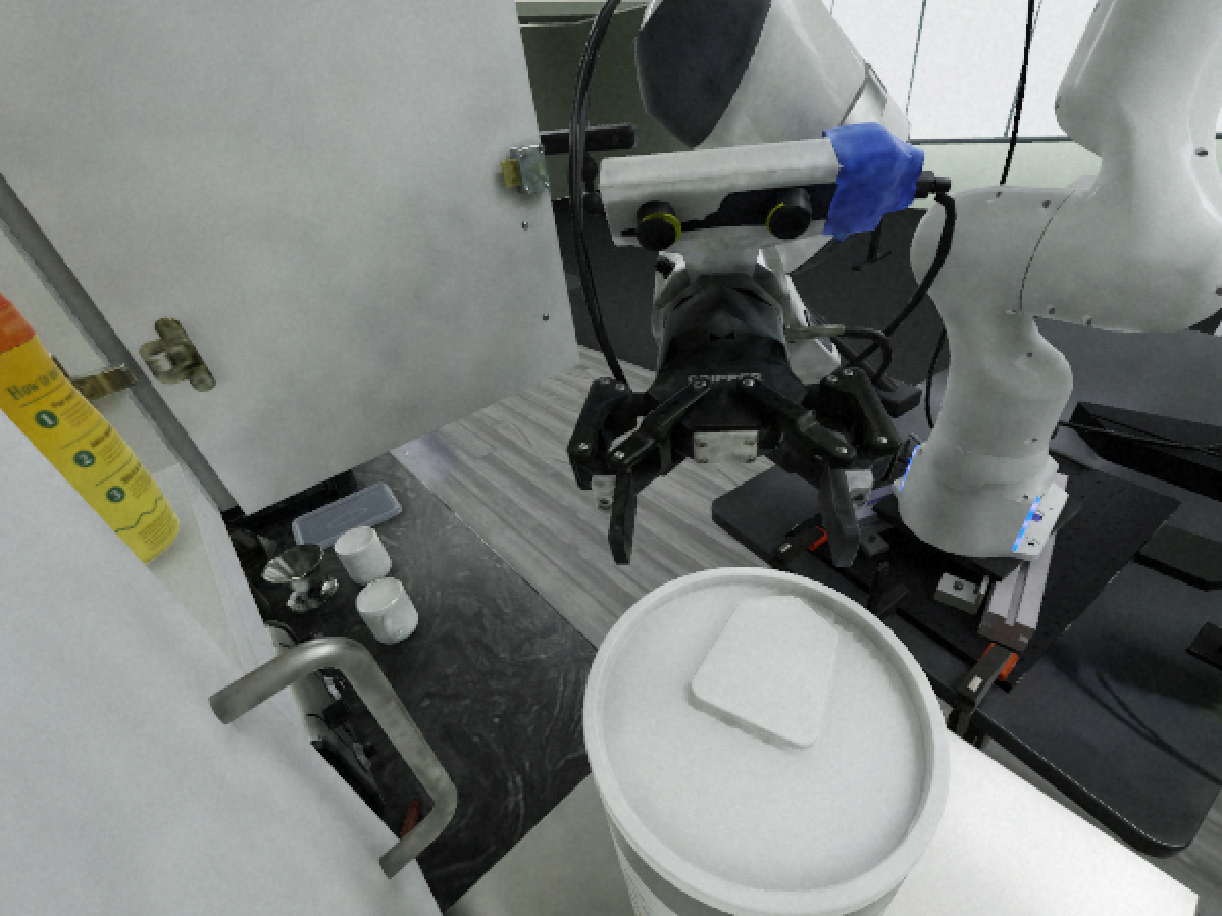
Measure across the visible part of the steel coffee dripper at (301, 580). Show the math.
Physical size: about 12.6 cm
Opposite edges: (286, 550), (315, 607)
Size in pixels = sqrt((315 - 286)^2 + (607 - 550)^2) = 64 px
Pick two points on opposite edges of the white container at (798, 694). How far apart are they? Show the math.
Physical size: about 6.9 cm
Opposite edges: (616, 851), (948, 752)
Size in pixels = sqrt((948 - 616)^2 + (851 - 752)^2) = 346 px
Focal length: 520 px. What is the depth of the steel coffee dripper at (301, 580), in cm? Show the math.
Distance from the camera = focal length * physical size / size in pixels = 520 * 12.6 / 64 = 102.4 cm
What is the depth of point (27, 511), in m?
0.09
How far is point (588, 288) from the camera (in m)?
0.27
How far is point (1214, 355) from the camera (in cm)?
106.2
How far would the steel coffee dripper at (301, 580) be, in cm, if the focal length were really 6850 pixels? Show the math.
Distance from the camera = focal length * physical size / size in pixels = 6850 * 12.6 / 64 = 1348.6 cm
